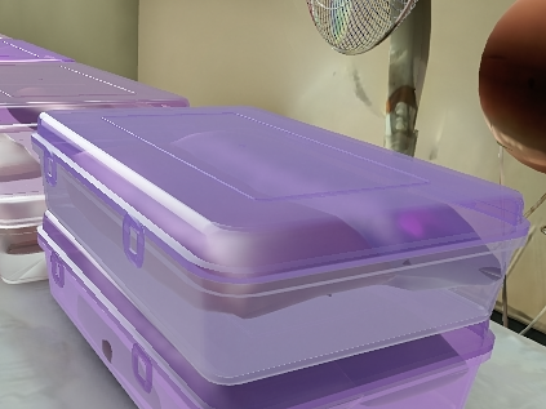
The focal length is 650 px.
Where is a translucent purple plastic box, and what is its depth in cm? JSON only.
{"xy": [302, 263], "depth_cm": 13.8}
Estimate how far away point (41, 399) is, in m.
0.207
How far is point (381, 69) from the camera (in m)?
1.812
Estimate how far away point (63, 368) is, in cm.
22.4
